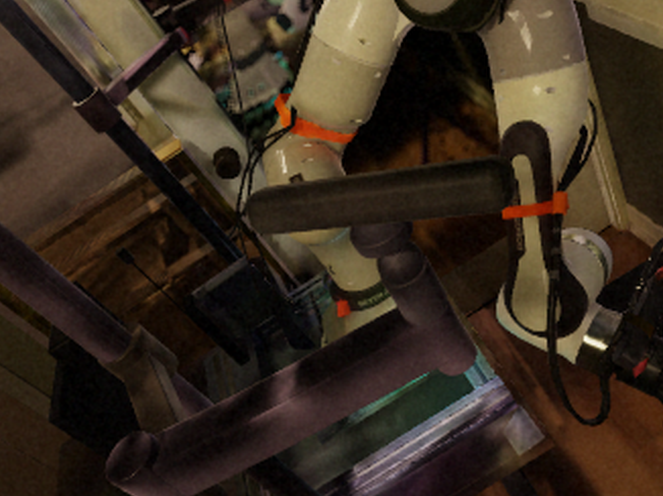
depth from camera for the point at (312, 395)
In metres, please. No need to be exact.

0.4

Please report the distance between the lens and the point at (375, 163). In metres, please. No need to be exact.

1.6

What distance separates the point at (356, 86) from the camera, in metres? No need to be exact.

0.8

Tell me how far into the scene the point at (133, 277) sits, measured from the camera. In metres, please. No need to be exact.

1.6

